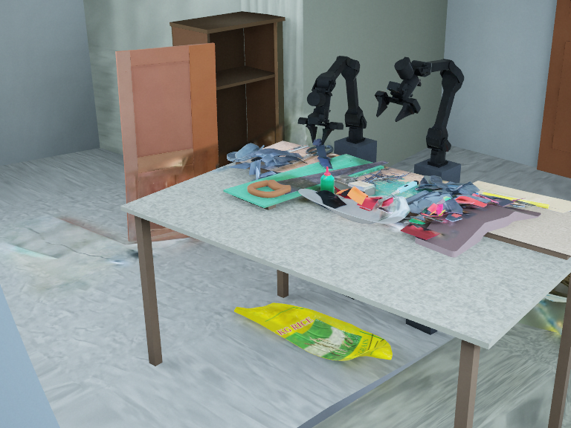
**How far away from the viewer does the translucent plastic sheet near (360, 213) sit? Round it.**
2.9 meters.

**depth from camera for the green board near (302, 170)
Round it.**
3.2 meters.

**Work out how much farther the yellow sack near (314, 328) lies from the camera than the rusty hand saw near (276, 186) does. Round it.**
0.5 meters.

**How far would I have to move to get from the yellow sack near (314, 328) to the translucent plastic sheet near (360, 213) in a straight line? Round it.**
0.8 meters.

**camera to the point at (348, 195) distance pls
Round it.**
2.8 meters.

